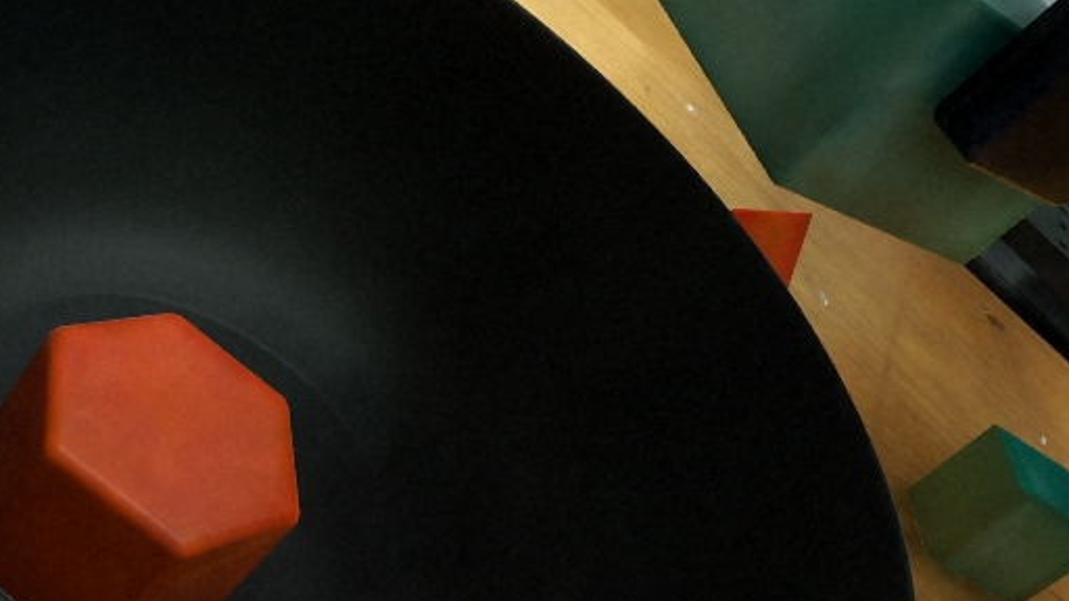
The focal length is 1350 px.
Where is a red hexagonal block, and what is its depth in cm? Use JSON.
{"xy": [163, 524], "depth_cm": 16.0}
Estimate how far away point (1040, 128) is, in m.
0.131
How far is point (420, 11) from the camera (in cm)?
24.3
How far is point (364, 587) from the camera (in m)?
0.214
